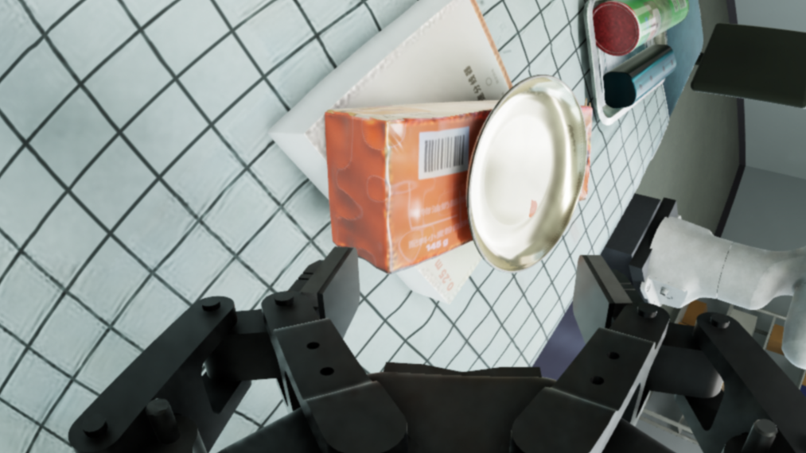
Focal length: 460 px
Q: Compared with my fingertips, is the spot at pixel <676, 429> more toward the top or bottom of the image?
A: The spot at pixel <676, 429> is closer to the bottom edge than the fingertips.
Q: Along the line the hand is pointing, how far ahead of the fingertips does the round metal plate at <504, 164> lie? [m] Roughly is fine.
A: Approx. 0.16 m.
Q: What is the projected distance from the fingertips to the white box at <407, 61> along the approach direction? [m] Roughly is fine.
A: About 0.17 m along the axis.
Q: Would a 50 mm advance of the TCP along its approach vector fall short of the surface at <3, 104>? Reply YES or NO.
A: NO
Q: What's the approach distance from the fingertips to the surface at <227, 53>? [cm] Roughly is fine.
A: 12 cm.
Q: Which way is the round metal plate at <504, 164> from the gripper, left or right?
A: right
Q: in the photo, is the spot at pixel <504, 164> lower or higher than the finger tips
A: The spot at pixel <504, 164> is higher in the photo.
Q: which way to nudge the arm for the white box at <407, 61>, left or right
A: Going by the photo, left.
